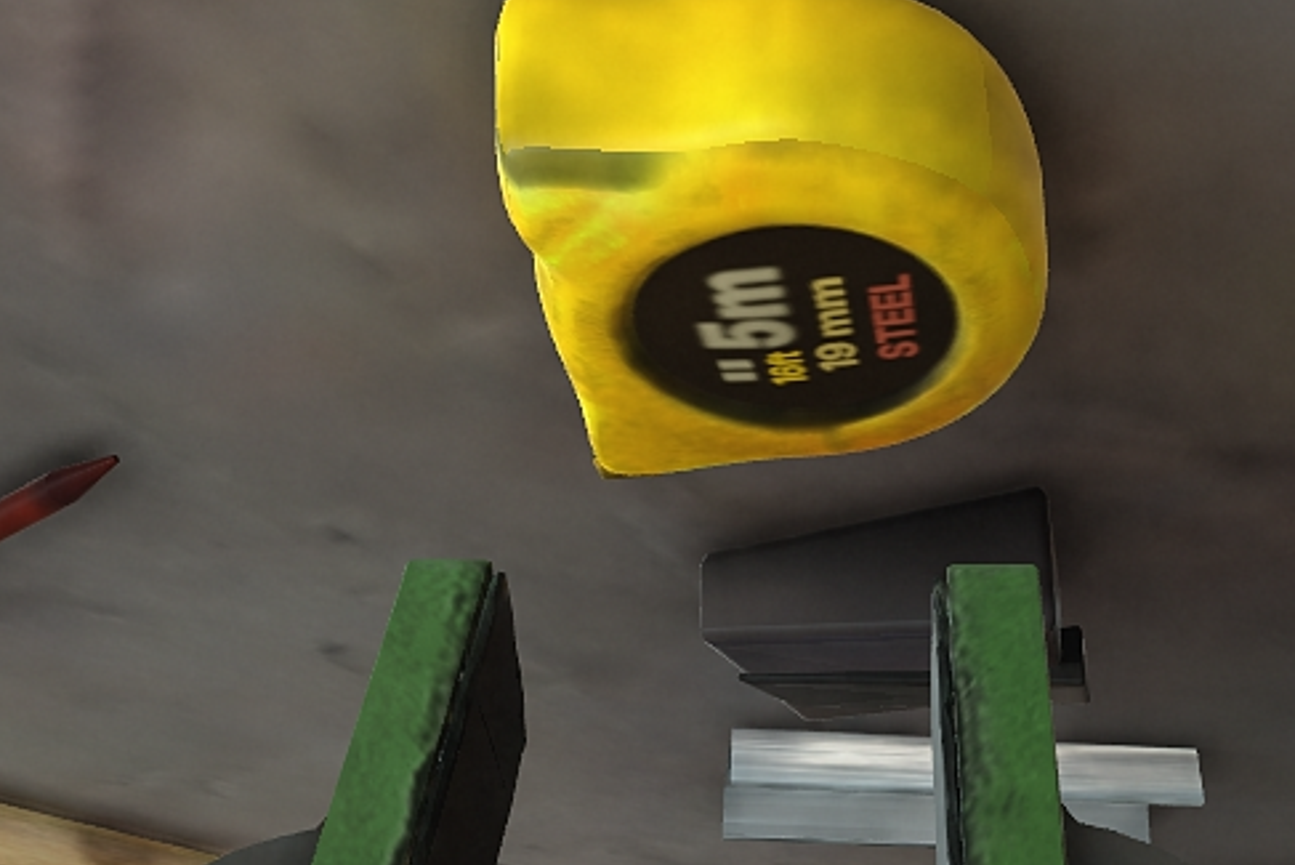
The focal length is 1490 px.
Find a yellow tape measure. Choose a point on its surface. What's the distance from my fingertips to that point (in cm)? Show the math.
Where the fingertips would meet: at (725, 647), depth ≈ 13.3 cm
Yellow tape measure: at (791, 219), depth ≈ 16.8 cm
Forward = object depth - fingertip depth = 16.8 - 13.3 = 3.5 cm
Right of the fingertips ≈ 0.4 cm
Down from the fingertips ≈ -4.6 cm
Distance = √(forward² + right² + down²) = √(3.5² + 0.4² + (-4.6)²) = 5.8 cm
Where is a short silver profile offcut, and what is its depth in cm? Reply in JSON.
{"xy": [825, 767], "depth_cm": 39.0}
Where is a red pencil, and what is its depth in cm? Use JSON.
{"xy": [30, 509], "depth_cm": 28.1}
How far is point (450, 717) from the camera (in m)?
0.112
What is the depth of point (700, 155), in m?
0.164
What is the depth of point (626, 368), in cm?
19.6
